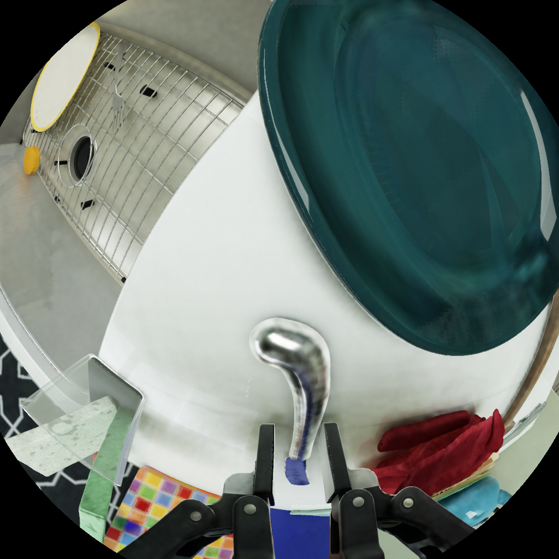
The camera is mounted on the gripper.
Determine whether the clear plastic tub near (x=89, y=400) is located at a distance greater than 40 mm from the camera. Yep.
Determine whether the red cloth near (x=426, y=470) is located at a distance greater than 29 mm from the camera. Yep.
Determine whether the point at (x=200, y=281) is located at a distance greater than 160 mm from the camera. Nope.
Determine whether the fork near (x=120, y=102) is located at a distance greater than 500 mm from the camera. Nope.
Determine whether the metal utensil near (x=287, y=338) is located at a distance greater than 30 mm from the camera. Yep.
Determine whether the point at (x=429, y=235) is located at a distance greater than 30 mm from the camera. Yep.
